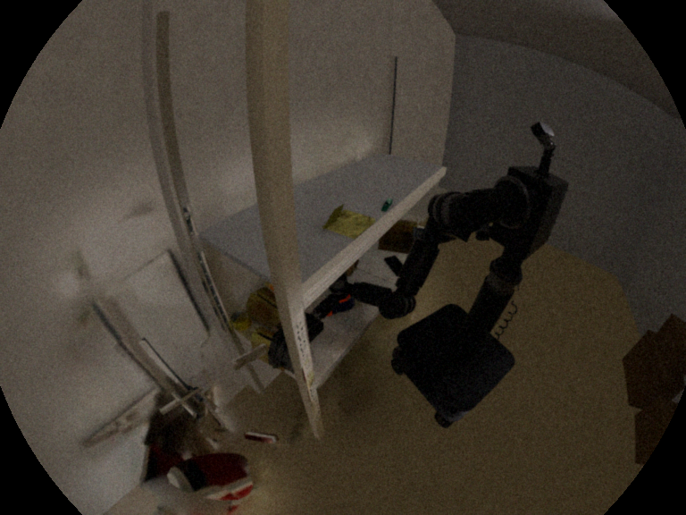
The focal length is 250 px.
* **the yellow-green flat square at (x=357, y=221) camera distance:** 32.1 in
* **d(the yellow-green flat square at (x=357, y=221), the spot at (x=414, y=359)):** 35.2 in
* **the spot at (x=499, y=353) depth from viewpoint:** 49.7 in
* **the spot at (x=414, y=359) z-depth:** 50.3 in
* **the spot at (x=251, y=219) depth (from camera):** 32.9 in
